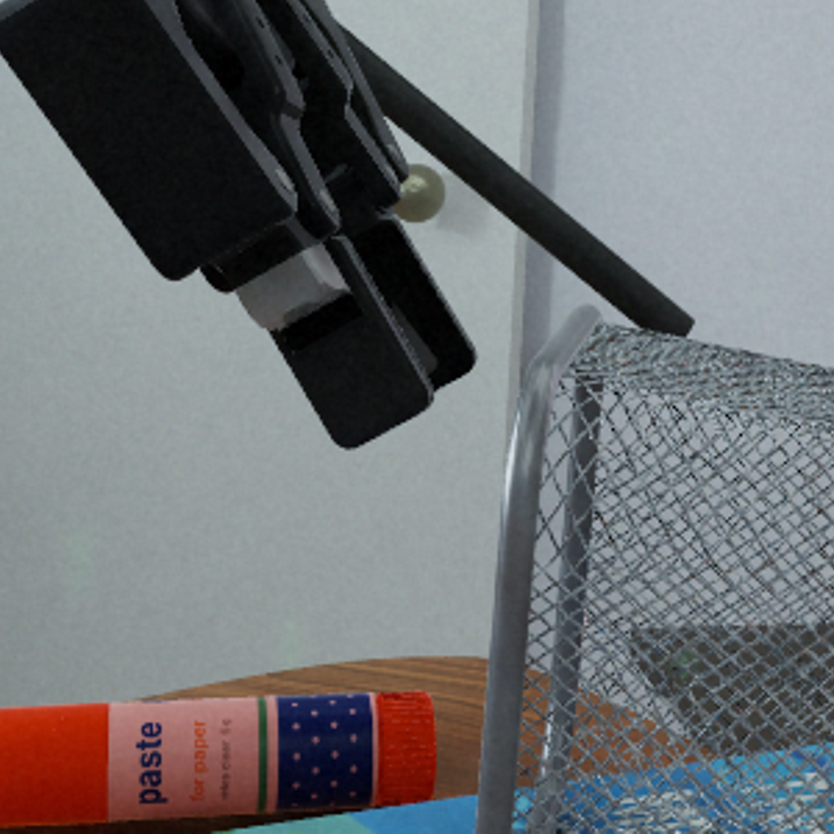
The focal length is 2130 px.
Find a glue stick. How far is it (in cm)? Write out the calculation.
Location: (257, 763)
Edge pixels: (27, 766), (436, 747)
Apparent size = √((436 - 27)² + (766 - 747)²) = 409 px
Real size ≈ 9.5 cm
Depth = focal length · real size / apparent size = 2130 · 9.5 / 409 = 49.5 cm
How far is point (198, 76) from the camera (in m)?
0.378
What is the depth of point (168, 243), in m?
0.385
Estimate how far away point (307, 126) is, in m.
0.457
